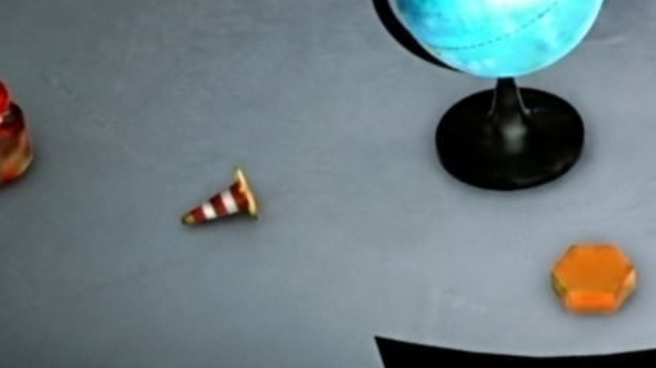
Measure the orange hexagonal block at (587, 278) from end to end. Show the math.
Physical size ≈ 5.1 cm
Edges: (551, 278), (633, 278)
Size in pixels = 633 - 551 = 82 px
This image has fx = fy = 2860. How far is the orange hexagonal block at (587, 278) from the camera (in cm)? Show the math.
Depth = focal length * physical size / size in pixels = 2860 * 5.1 / 82 = 177.9 cm
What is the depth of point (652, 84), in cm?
196.9
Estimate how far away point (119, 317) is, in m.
1.818
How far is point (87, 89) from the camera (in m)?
2.015
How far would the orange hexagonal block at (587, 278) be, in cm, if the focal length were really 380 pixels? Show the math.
Depth = focal length * physical size / size in pixels = 380 * 5.1 / 82 = 23.6 cm
